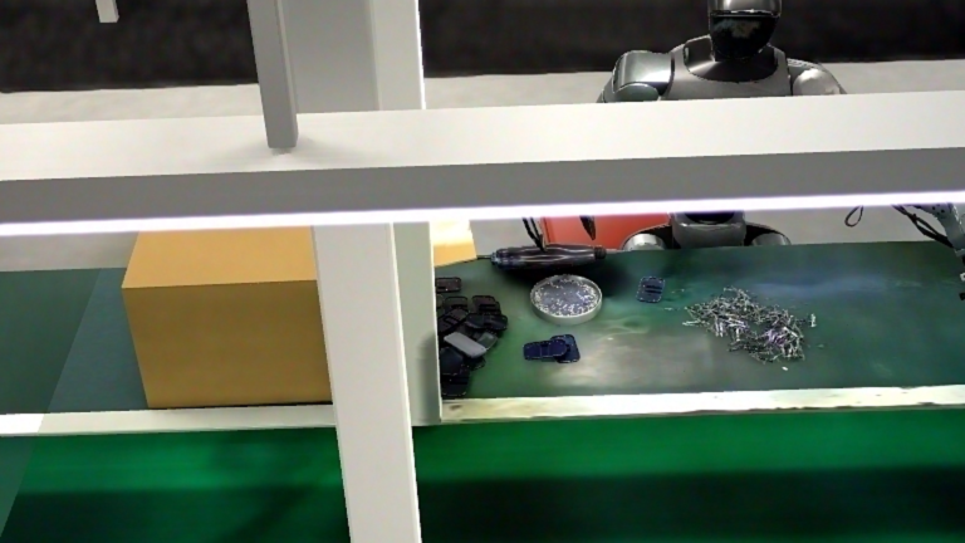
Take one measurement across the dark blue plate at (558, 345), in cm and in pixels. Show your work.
Physical size ~ 6.9 cm
Opposite edges: (522, 352), (565, 346)
Size in the image = sqrt((565 - 522)**2 + (352 - 346)**2) = 43 px
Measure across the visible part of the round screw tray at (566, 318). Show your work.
Physical size ~ 12.0 cm
Opposite edges: (530, 300), (601, 300)
Size in the image = 601 - 530 = 71 px
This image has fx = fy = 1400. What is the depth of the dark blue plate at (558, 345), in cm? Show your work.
Depth = focal length * physical size / size in the image = 1400 * 6.9 / 43 = 224.7 cm
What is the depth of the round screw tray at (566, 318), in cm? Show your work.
Depth = focal length * physical size / size in the image = 1400 * 12.0 / 71 = 236.6 cm
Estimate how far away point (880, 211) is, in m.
3.893
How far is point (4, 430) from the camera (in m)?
2.144
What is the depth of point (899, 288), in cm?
236.1
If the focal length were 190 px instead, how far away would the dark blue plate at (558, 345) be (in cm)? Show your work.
Depth = focal length * physical size / size in the image = 190 * 6.9 / 43 = 30.5 cm
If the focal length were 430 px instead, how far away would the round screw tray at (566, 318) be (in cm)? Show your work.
Depth = focal length * physical size / size in the image = 430 * 12.0 / 71 = 72.7 cm
